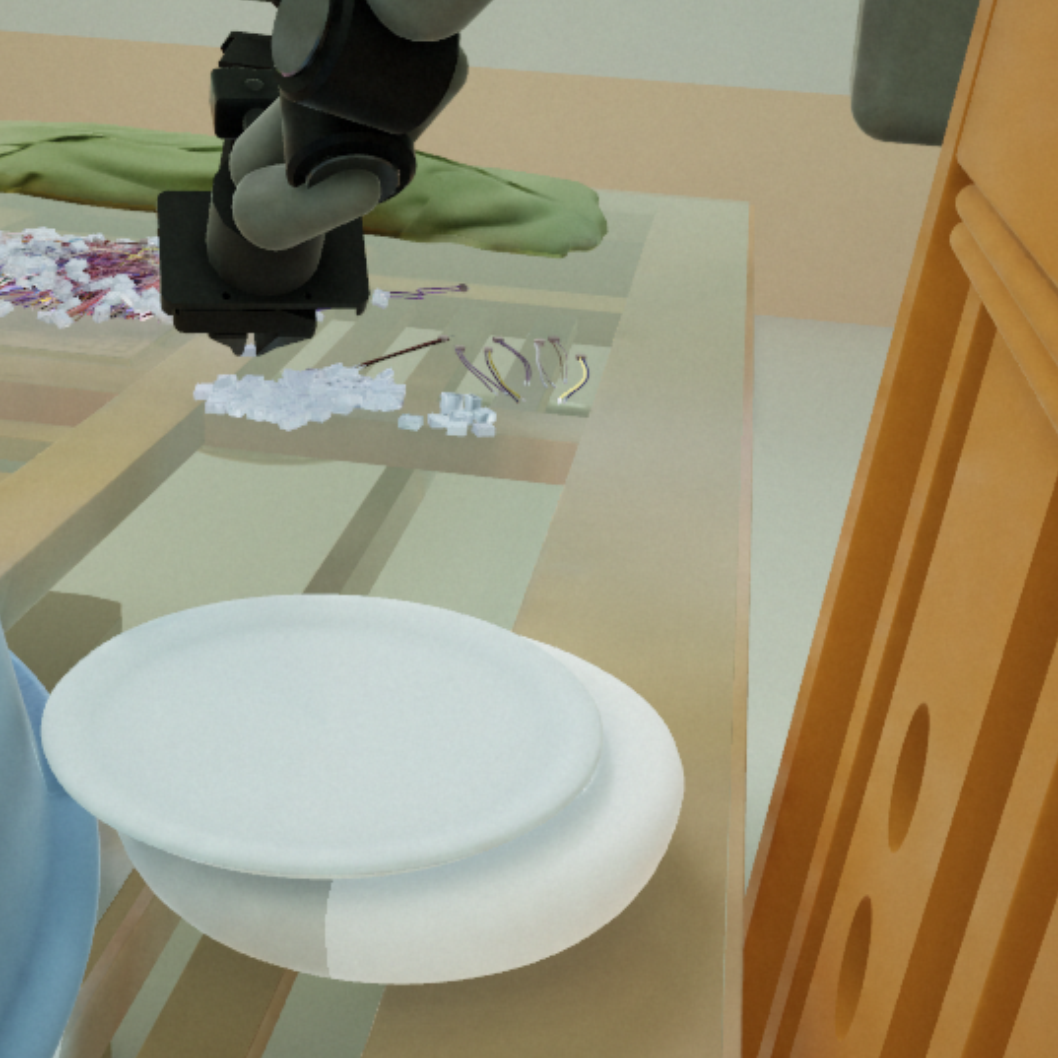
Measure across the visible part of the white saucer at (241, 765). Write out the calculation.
Physical size ≈ 14.5 cm
Edge pixels: (41, 736), (602, 736)
Size in pixels = 602 - 41 = 561 px
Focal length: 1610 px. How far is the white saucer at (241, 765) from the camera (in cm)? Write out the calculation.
Depth = focal length · physical size / size in pixels = 1610 · 14.5 / 561 = 41.6 cm
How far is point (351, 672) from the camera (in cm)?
46.6
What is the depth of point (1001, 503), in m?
0.36
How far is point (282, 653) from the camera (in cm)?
47.5
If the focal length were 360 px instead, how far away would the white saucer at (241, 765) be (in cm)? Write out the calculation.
Depth = focal length · physical size / size in pixels = 360 · 14.5 / 561 = 9.3 cm
